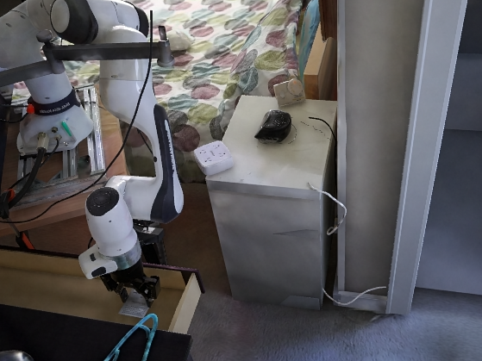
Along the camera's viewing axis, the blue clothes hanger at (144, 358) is 3 ft out.
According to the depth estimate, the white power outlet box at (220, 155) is 5 ft from the camera.
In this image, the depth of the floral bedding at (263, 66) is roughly 7 ft.
